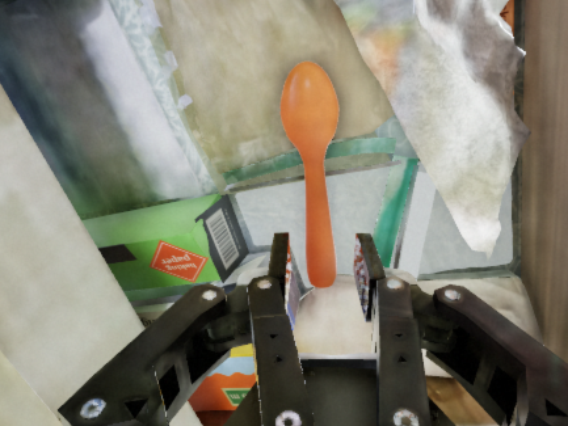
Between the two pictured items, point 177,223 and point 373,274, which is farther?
point 177,223

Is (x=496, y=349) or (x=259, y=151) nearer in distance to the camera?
(x=496, y=349)

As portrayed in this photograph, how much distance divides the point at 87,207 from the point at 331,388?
26.1cm

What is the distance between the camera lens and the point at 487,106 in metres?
0.189

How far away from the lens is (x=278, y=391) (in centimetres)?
9.1

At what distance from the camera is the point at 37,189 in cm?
16.9

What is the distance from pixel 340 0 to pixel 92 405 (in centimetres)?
19.9

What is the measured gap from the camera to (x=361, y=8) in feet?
0.622

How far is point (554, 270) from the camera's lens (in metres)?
0.196

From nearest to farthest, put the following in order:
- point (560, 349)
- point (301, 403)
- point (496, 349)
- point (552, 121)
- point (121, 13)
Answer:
point (301, 403)
point (496, 349)
point (552, 121)
point (560, 349)
point (121, 13)

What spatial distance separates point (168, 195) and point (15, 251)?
0.129 metres

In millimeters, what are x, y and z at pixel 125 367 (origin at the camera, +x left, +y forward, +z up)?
(42, 104, -41)

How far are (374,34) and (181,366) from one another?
0.171m

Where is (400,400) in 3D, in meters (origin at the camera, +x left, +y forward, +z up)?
(-0.027, 0.088, -0.044)

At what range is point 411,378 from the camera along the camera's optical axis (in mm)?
93

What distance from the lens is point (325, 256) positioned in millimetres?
267

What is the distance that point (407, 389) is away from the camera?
90 millimetres
